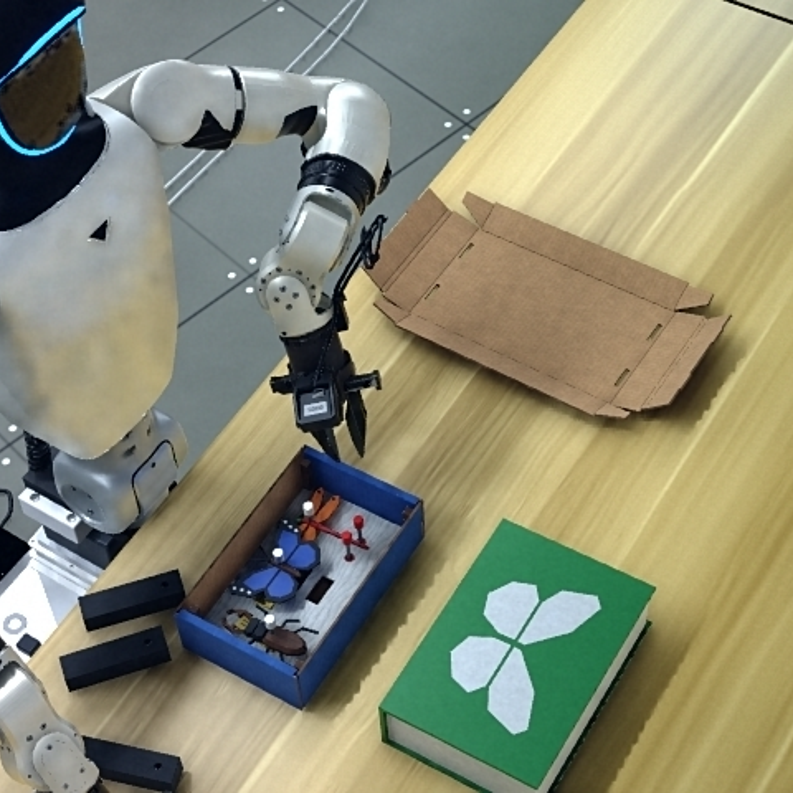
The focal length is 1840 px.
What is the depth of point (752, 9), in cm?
213.7
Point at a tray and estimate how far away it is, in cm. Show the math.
Location: (271, 511)
Edges: (230, 672), (369, 474)
Size in pixels = sqrt((369 - 230)**2 + (672 - 474)**2) = 242 px
Physical size ~ 22.3 cm
Distance = focal length * physical size / size in pixels = 1840 * 22.3 / 242 = 169.6 cm
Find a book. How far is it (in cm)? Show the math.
Location: (498, 688)
Edges: (450, 776), (580, 553)
Size in pixels = sqrt((580 - 450)**2 + (776 - 553)**2) = 258 px
Physical size ~ 22.7 cm
Distance = focal length * physical size / size in pixels = 1840 * 22.7 / 258 = 161.9 cm
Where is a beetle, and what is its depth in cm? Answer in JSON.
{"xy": [286, 641], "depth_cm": 163.4}
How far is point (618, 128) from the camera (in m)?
2.037
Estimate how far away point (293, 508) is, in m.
1.740
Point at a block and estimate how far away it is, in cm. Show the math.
Location: (132, 648)
Edges: (62, 674), (166, 642)
Size in pixels = sqrt((166 - 62)**2 + (674 - 642)**2) = 109 px
Physical size ~ 9.6 cm
Distance = focal length * physical size / size in pixels = 1840 * 9.6 / 109 = 162.1 cm
